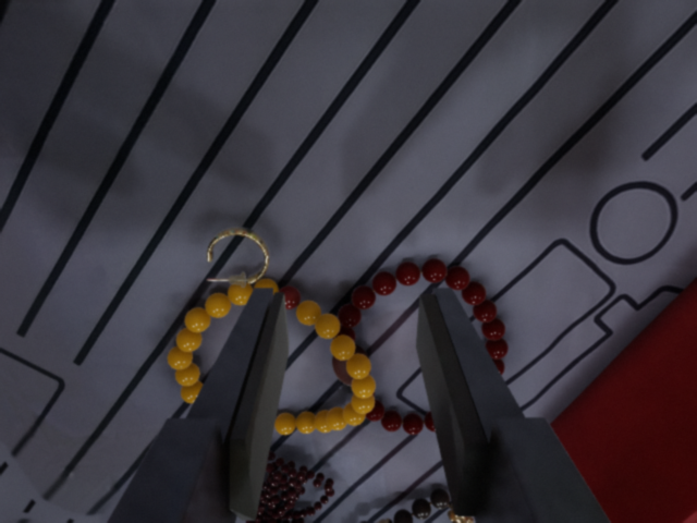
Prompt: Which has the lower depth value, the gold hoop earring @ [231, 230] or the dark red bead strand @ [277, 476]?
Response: gold hoop earring

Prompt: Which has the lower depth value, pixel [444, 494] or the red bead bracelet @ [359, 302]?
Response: red bead bracelet @ [359, 302]

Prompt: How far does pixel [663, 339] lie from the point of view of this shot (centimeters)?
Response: 14.3

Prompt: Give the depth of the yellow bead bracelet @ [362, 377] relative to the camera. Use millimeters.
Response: 136

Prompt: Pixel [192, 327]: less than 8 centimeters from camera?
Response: No.

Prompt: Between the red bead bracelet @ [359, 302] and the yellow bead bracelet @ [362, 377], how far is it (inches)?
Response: 0.9

